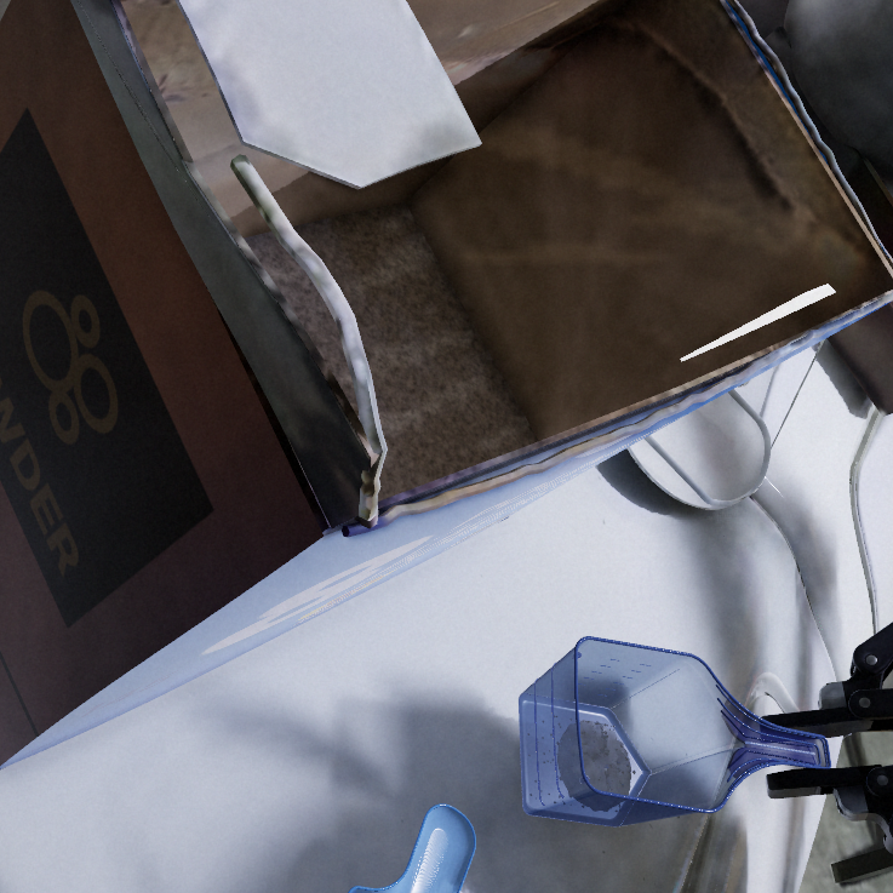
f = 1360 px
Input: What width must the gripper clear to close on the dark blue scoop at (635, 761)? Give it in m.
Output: 0.069 m
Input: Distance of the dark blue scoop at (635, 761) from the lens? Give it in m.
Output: 0.612 m
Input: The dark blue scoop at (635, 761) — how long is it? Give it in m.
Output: 0.135 m
